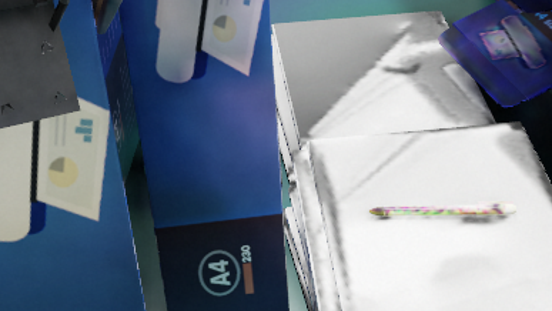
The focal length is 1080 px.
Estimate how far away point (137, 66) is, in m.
0.532
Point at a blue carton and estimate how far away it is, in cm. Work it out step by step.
Position in the image: (203, 243)
Endpoints: (135, 118), (276, 109)
Span in the image = √((276 - 135)² + (118 - 109)²) = 141 px
Physical span ≈ 7.2 cm
Distance from the camera = focal length × physical span / span in the image = 1080 × 7.2 / 141 = 55.1 cm
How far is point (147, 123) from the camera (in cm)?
55.3
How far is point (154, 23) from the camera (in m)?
0.520
